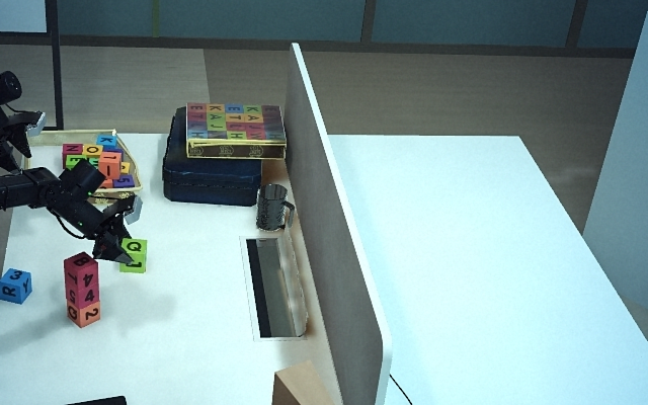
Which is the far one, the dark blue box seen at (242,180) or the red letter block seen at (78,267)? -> dark blue box
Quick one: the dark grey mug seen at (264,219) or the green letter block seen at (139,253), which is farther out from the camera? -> dark grey mug
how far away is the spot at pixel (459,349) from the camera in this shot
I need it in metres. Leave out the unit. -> 2.18
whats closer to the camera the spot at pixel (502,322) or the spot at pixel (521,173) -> spot at pixel (502,322)
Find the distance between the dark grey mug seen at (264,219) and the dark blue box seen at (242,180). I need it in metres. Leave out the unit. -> 0.12
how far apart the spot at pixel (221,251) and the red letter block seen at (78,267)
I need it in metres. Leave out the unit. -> 0.43
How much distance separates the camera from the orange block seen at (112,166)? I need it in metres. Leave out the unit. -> 2.50
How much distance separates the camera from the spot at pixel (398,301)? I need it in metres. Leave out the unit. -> 2.31
